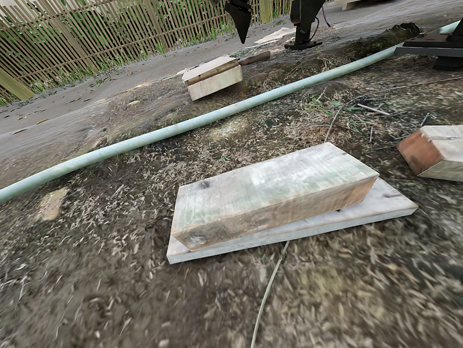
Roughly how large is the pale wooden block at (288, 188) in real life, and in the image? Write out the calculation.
Actual size ≈ 18.6 cm
Edge pixels: (172, 223), (367, 165)
Apparent size = sqrt((367 - 172)^2 + (223 - 165)^2) = 203 px
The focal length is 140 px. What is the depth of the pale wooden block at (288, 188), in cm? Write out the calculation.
Depth = focal length * actual size / apparent size = 140 * 18.6 / 203 = 12.8 cm
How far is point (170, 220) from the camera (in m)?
0.210
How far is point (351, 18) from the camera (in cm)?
149.6
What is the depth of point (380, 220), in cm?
14.7
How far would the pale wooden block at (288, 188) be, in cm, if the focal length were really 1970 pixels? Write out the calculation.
Depth = focal length * actual size / apparent size = 1970 * 18.6 / 203 = 180.5 cm
